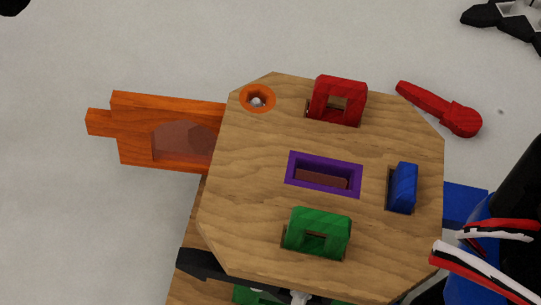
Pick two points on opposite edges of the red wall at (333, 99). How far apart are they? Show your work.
Real size ~ 2.0 cm
Endpoints: (312, 95), (364, 105)
Apparent size = sqrt((364 - 312)**2 + (105 - 95)**2) = 53 px
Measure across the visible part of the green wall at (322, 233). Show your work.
Real size ~ 2.0 cm
Endpoints: (287, 226), (348, 239)
Apparent size = sqrt((348 - 287)**2 + (239 - 226)**2) = 62 px
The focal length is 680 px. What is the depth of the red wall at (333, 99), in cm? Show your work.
Depth = focal length * real size / apparent size = 680 * 2.0 / 53 = 25.7 cm
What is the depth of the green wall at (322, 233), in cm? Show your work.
Depth = focal length * real size / apparent size = 680 * 2.0 / 62 = 21.9 cm
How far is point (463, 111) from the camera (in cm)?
37.6
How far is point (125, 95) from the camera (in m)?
0.286
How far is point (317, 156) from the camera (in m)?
0.259
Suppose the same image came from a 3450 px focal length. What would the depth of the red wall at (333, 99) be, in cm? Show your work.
Depth = focal length * real size / apparent size = 3450 * 2.0 / 53 = 130.2 cm
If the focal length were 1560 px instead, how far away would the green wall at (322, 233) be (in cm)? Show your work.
Depth = focal length * real size / apparent size = 1560 * 2.0 / 62 = 50.3 cm
